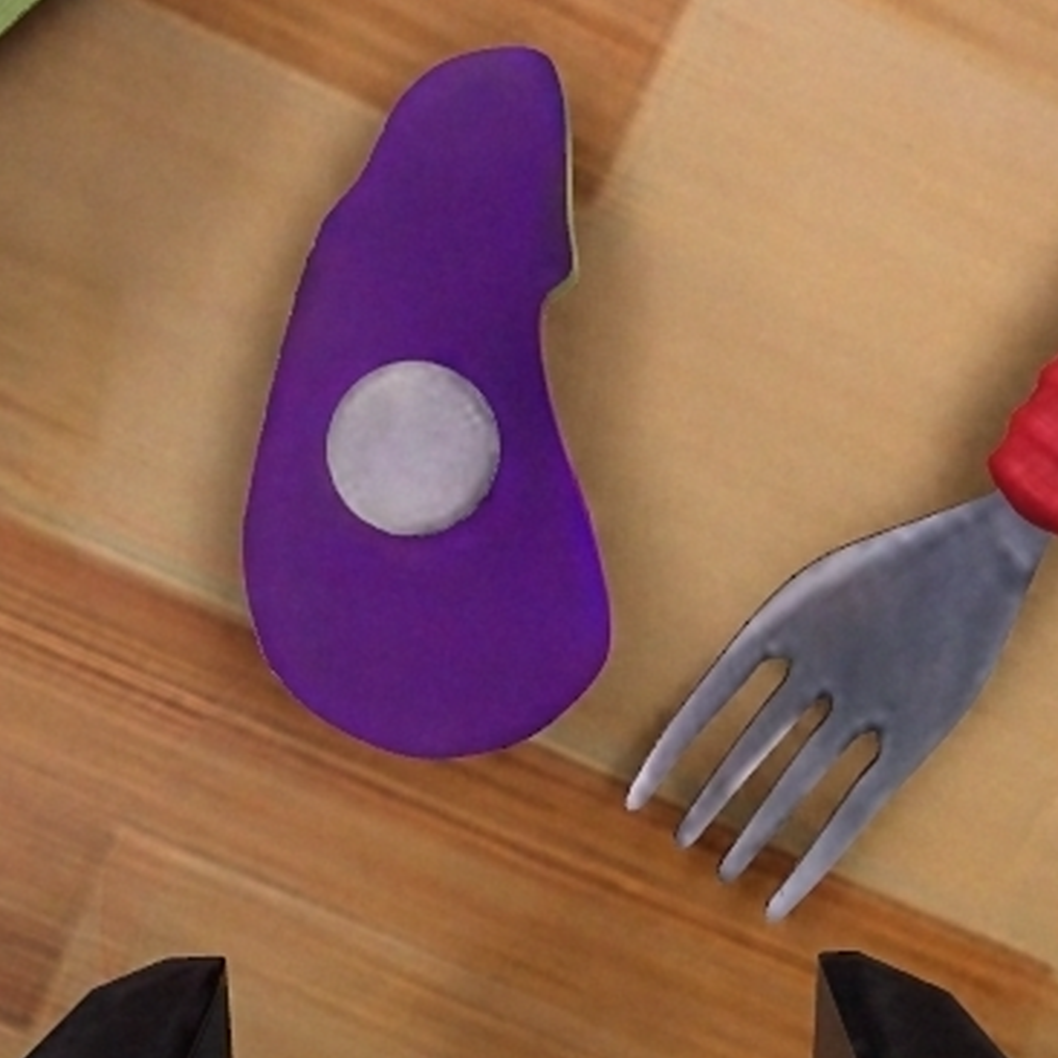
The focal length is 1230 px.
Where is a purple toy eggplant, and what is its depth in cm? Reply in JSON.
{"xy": [383, 533], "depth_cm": 12.0}
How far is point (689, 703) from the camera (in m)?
0.139
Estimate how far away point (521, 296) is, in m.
0.120
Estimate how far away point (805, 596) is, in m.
0.137
